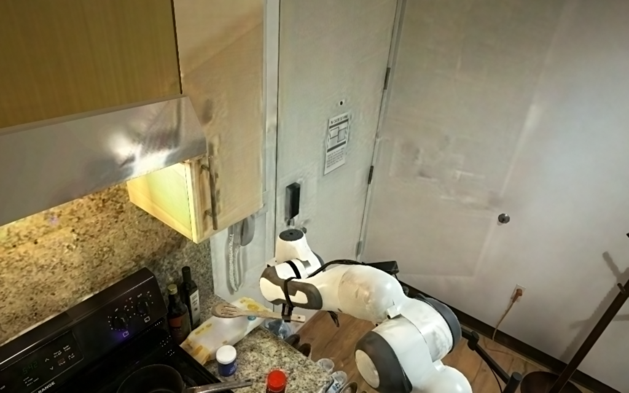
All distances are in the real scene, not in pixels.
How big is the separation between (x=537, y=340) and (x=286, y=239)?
2141mm

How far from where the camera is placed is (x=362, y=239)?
2824 millimetres

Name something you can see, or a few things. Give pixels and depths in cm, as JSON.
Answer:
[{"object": "wooden spoon", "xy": [239, 312], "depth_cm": 126.7}]

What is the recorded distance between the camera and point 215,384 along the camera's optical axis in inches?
43.00

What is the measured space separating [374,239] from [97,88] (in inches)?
95.59

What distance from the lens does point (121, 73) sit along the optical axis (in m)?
0.671

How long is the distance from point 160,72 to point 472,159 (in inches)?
75.50

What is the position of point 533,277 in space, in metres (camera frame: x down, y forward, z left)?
(0.480, 2.261, -1.292)

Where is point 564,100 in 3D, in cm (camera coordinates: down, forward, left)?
(-46.3, 184.7, -120.3)

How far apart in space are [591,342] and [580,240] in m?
0.523

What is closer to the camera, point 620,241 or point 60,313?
point 60,313

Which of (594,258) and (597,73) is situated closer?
(597,73)

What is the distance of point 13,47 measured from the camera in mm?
536

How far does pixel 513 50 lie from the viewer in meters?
1.895

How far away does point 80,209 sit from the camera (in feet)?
3.318

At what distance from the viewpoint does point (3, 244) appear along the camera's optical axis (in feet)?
2.930

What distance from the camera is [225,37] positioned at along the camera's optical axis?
2.684 feet

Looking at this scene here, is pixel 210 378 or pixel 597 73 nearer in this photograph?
pixel 210 378
